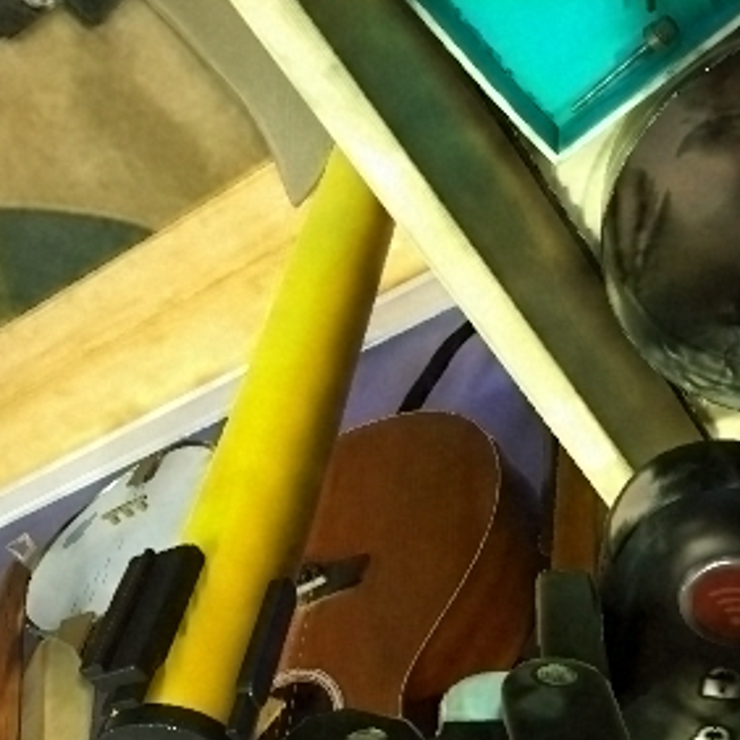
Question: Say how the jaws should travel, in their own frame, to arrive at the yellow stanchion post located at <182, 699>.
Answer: Left 0.159 metres, then down 0.171 metres, then forward 0.297 metres.

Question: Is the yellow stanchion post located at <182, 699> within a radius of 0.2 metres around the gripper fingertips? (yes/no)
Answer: No.

